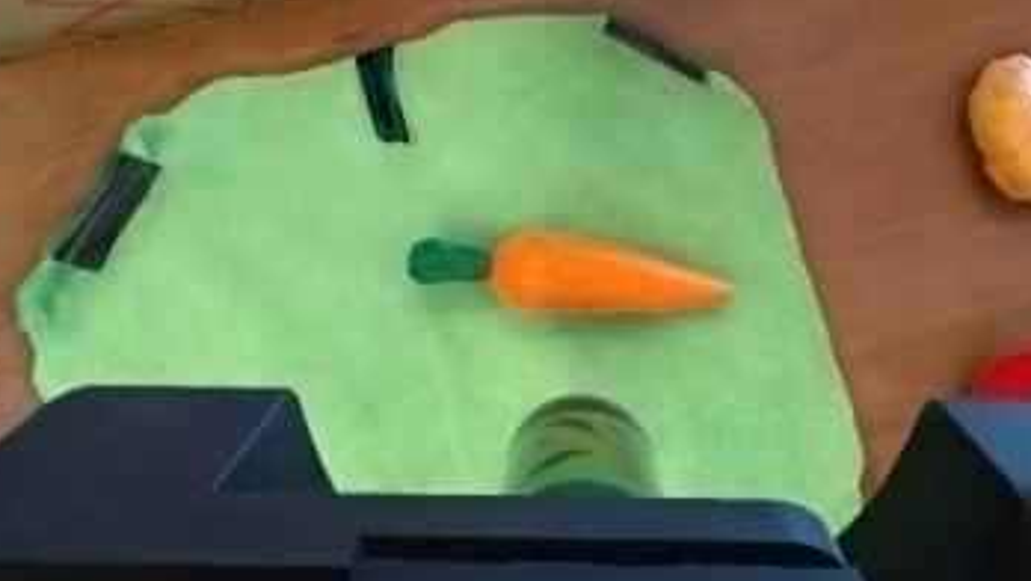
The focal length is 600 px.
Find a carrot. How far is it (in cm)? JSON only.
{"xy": [531, 274], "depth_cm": 20.9}
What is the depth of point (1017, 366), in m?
0.21
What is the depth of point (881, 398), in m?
0.24
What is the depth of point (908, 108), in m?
0.25
